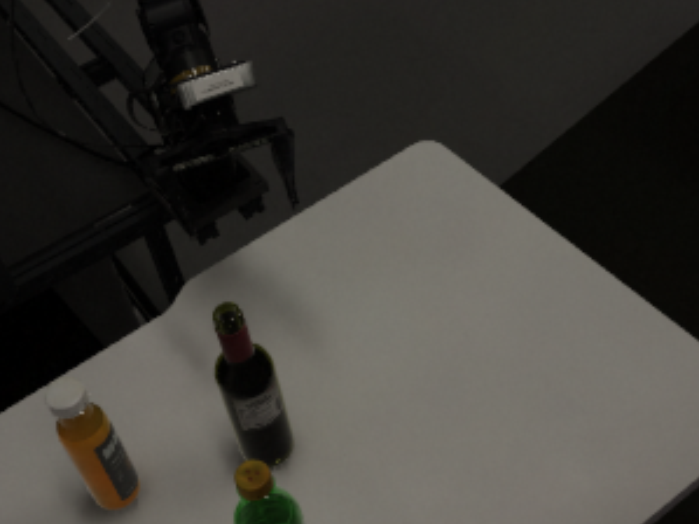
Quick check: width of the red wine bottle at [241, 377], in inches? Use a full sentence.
For the red wine bottle at [241, 377], the width is 2.4 inches.
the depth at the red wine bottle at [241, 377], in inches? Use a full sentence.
The red wine bottle at [241, 377] is at a depth of 40.8 inches.
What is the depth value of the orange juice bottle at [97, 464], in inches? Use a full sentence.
The camera sees the orange juice bottle at [97, 464] at a depth of 42.2 inches.
